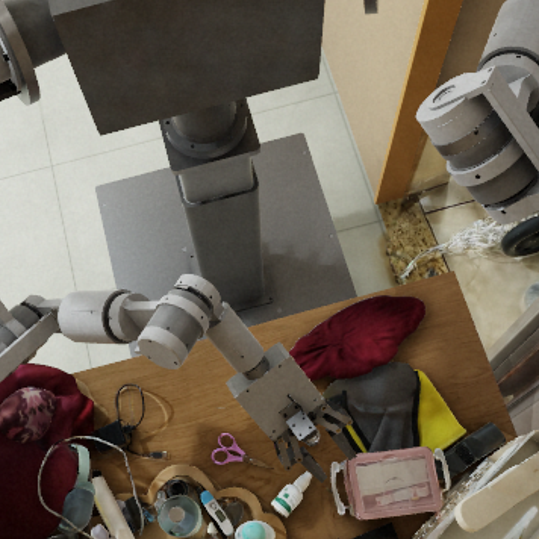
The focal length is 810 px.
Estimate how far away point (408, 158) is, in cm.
223.2
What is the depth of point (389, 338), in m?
1.296
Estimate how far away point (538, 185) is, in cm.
76.5
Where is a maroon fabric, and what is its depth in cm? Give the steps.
Location: (353, 356)
Opposite edges: (344, 307), (379, 366)
Apparent span = √((379 − 344)² + (366 − 307)²) = 69 px
Actual span ≈ 11.1 cm
Distance from the camera = focal length × actual span / apparent span = 810 × 11.1 / 69 = 130.3 cm
